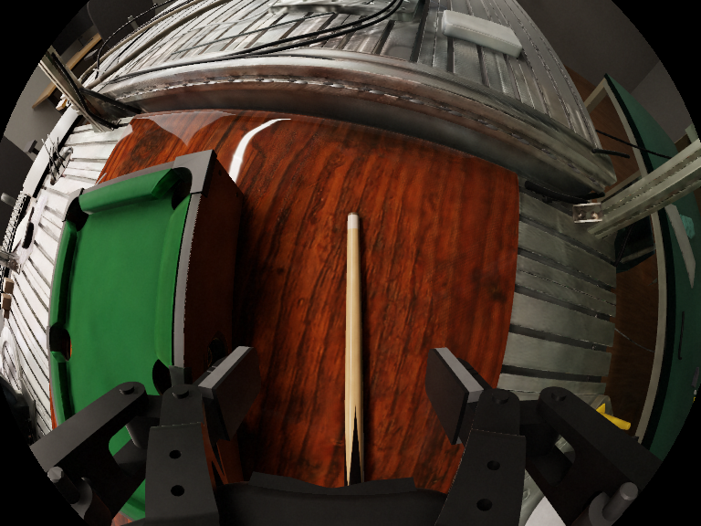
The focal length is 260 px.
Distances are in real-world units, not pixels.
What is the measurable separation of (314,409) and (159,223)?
204 millimetres

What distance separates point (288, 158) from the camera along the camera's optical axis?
0.809ft

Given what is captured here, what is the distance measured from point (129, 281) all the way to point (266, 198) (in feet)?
0.498

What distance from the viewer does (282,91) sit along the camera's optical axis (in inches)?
9.90

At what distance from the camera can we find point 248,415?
0.615 feet

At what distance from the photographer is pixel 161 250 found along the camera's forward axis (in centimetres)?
16.3

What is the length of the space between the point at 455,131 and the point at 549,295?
210mm

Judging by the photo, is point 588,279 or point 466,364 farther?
point 588,279

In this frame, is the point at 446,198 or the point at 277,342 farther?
the point at 446,198

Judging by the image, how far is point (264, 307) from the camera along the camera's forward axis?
0.212 m

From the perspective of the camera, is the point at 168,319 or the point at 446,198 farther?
the point at 446,198

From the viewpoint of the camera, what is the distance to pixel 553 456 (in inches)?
1.69

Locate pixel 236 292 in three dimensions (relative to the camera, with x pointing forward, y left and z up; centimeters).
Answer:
(21.5, 10.3, -2.7)

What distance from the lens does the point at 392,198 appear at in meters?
0.236

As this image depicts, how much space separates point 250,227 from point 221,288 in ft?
0.219

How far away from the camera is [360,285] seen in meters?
0.216

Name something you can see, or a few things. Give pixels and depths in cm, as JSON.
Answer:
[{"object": "white rectangular block", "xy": [482, 32], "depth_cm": 19.7}]

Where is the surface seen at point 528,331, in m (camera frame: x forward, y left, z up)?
(0.217, -0.188, -0.073)
